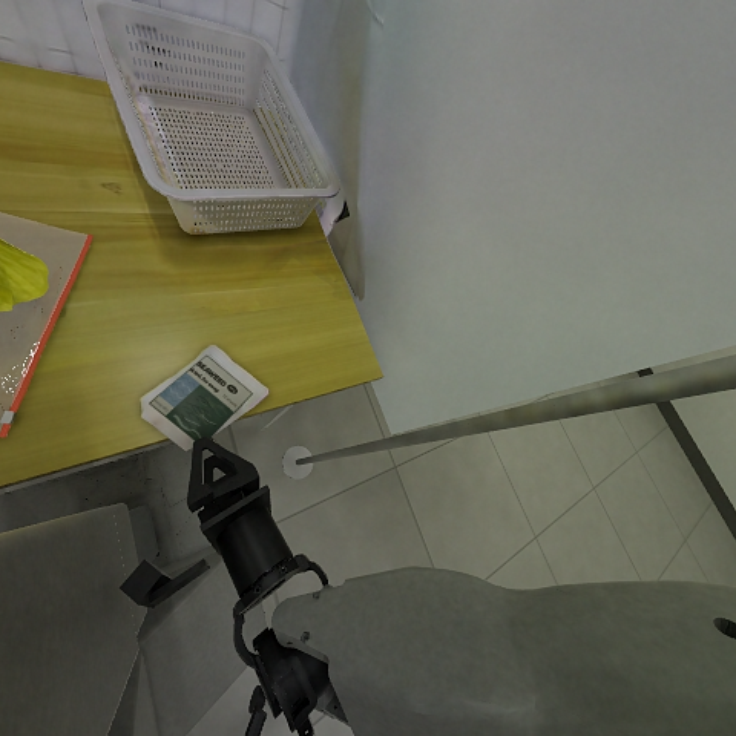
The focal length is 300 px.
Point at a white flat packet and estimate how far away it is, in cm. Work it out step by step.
Pixel: (216, 399)
Endpoints: (179, 370), (223, 427)
Apparent size = sqrt((223 - 179)**2 + (427 - 370)**2) = 72 px
True size ~ 9.2 cm
Depth = focal length * true size / apparent size = 300 * 9.2 / 72 = 38.3 cm
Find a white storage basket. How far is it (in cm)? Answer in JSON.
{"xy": [109, 16], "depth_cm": 41.3}
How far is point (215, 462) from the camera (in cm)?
37.5
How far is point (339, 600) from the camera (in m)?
0.240
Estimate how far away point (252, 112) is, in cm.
58.1
